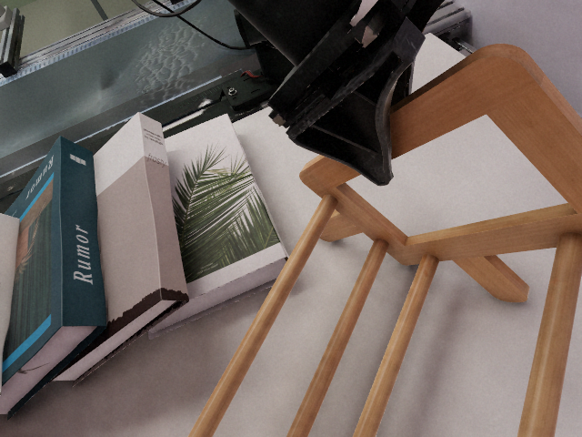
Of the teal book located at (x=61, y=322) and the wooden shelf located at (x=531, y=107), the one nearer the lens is the wooden shelf.
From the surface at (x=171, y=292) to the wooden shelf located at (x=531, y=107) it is 11 inches.
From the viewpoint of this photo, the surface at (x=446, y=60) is 22 inches away.
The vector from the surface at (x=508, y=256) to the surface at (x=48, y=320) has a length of 17 inches.
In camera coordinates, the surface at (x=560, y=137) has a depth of 7 inches.
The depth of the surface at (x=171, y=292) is 13 inches.
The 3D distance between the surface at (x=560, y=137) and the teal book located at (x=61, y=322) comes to 15 inches.
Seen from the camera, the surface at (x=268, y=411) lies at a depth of 13 inches.
